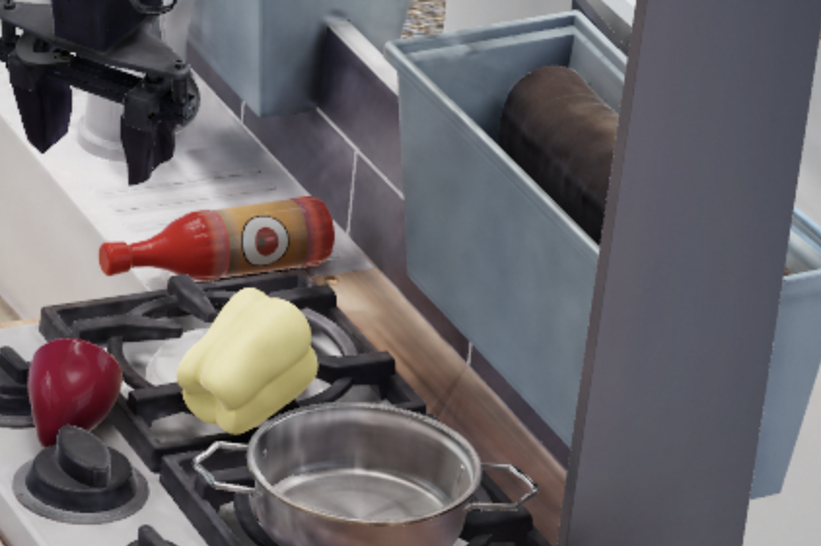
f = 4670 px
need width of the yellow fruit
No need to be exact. 6 cm
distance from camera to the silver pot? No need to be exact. 199 cm
